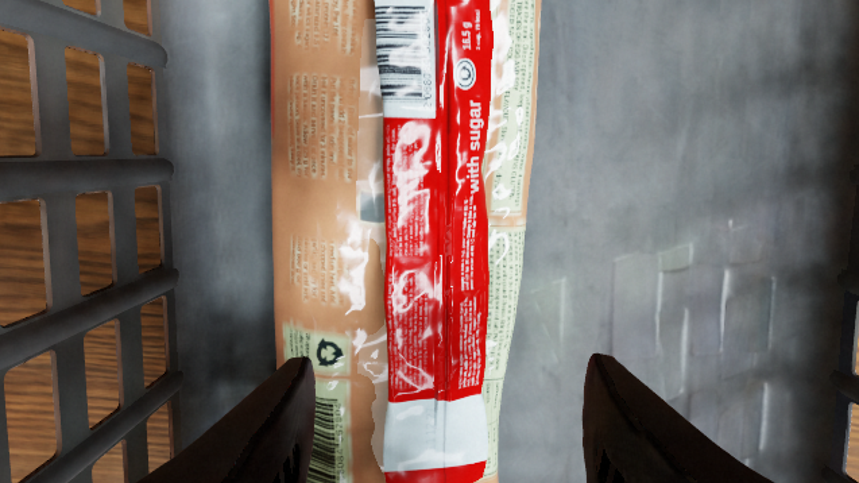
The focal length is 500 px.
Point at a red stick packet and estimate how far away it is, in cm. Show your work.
Position in the image: (442, 138)
Edge pixels: (384, 226), (487, 226)
Size in pixels = 487 - 384 = 103 px
True size: about 2.9 cm
Depth = focal length * true size / size in pixels = 500 * 2.9 / 103 = 14.1 cm
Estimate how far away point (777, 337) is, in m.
0.189
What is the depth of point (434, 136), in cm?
13.7
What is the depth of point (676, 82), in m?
0.178
